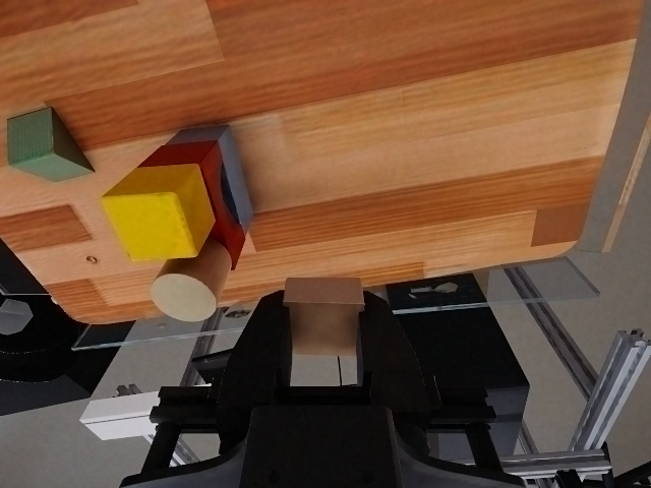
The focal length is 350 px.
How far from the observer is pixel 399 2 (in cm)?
16.5

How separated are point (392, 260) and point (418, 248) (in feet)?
0.068

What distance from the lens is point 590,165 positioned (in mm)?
211

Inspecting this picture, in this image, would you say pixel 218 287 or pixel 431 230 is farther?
pixel 431 230

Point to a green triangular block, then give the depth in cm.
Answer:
(37,136), 19.2 cm

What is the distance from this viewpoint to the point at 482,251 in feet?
0.815

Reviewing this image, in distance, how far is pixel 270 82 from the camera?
18.6 cm

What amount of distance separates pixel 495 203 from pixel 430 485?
185 mm

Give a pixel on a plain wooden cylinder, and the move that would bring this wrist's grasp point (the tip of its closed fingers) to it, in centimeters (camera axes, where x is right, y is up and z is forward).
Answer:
[200,291], offset (-5.3, 0.6, 0.9)

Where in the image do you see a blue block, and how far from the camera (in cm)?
[235,205], 19.6 cm

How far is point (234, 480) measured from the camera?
0.274 feet

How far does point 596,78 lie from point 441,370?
40.8 cm

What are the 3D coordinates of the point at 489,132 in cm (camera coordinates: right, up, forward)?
(9.4, 6.3, 20.0)

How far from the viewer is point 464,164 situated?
211mm

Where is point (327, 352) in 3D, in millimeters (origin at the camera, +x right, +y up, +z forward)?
(1, -44, 142)

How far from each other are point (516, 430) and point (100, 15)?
0.649m

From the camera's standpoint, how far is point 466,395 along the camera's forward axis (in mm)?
106

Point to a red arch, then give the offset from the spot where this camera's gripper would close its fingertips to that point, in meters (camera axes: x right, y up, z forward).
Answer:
(209,162), offset (-0.052, 0.064, 0.017)

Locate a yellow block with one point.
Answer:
[144,205]

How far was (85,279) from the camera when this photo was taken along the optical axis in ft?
0.877

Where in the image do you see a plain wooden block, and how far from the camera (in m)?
(340,306), 0.127 m

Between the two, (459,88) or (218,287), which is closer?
(218,287)

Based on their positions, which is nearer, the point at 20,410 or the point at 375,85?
the point at 375,85
